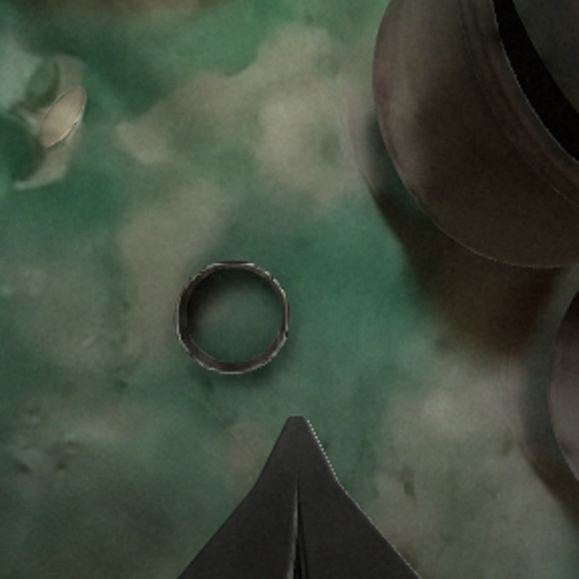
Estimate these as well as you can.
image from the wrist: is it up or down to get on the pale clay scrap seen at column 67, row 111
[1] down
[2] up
2
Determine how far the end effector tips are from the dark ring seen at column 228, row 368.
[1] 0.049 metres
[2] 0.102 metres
2
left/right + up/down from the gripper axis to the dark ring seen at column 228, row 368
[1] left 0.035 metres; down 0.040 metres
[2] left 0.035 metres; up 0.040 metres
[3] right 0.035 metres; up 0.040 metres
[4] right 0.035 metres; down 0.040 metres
1
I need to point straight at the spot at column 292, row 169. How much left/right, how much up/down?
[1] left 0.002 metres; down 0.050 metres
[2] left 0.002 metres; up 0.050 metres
2
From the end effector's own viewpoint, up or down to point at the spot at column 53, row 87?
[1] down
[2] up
2
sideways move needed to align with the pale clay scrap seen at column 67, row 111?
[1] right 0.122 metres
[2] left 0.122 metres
2
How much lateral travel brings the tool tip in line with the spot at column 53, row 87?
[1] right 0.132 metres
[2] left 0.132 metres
2
